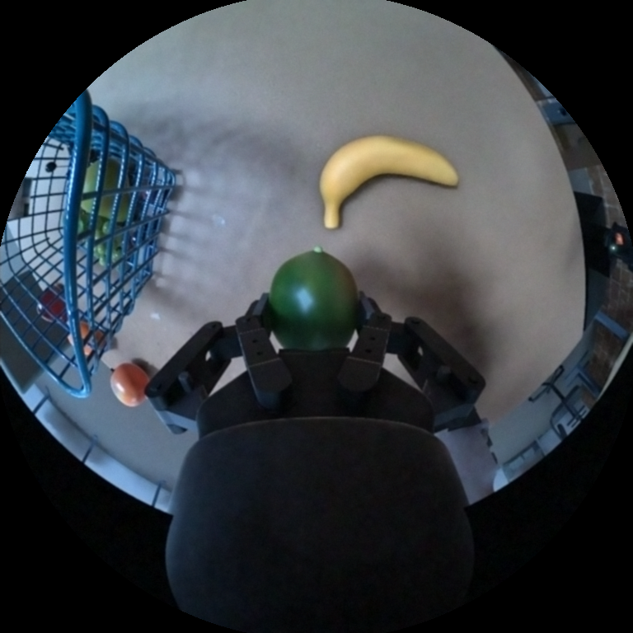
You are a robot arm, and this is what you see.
The banana at 415,162 lies roughly 0.166 m from the fingertips.
Measured sideways from the fingers, the position of the reddish orange fruit at 133,380 is 0.294 m left.
In the gripper's forward direction, the gap from the tips to the reddish orange fruit at 133,380 measures 0.048 m.
